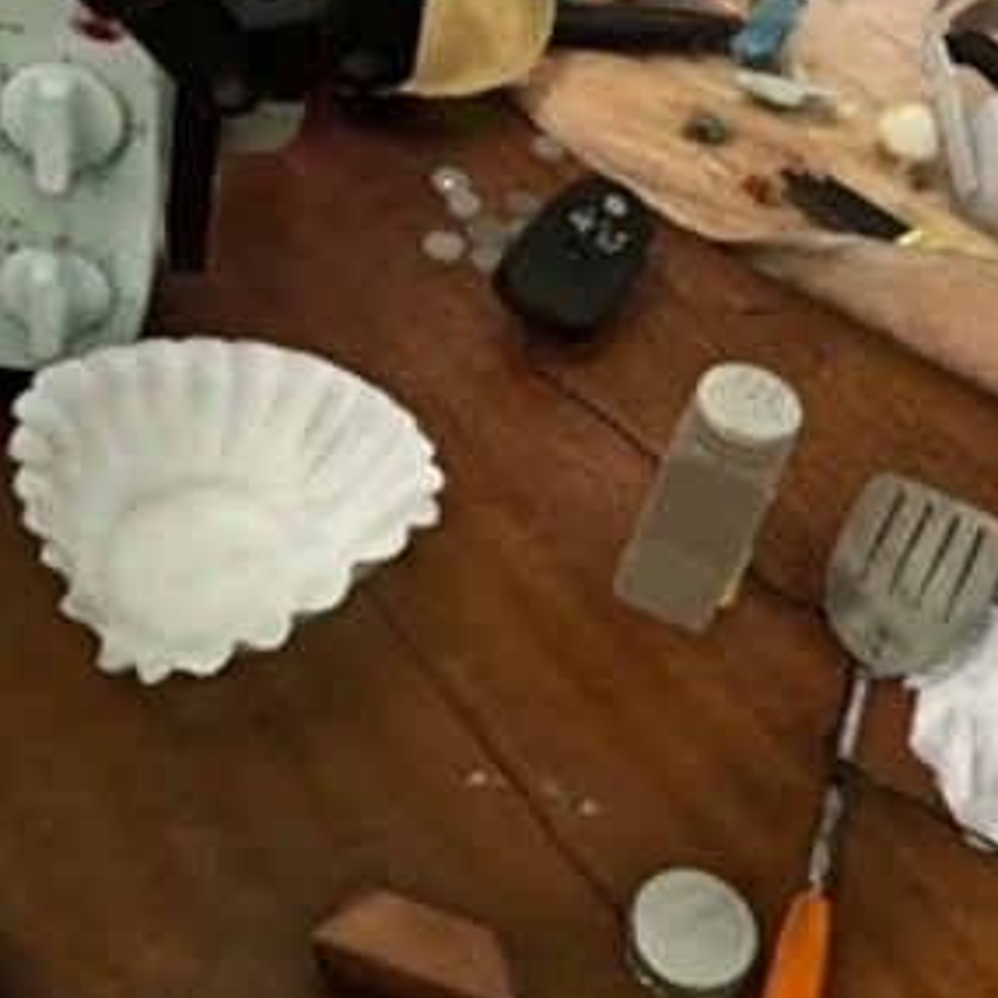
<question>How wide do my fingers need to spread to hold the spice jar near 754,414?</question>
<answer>Probably around 42 millimetres.</answer>
